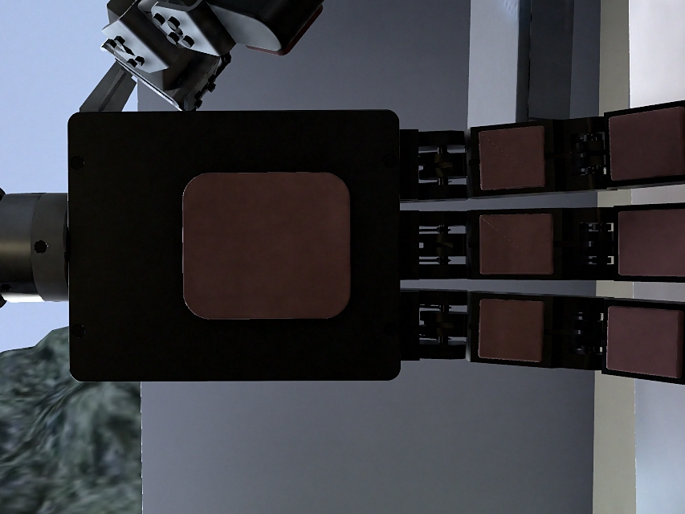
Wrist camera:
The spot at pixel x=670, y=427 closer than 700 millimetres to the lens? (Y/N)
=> Y
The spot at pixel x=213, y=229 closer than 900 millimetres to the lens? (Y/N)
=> Y
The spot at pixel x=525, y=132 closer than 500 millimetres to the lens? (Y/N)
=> Y
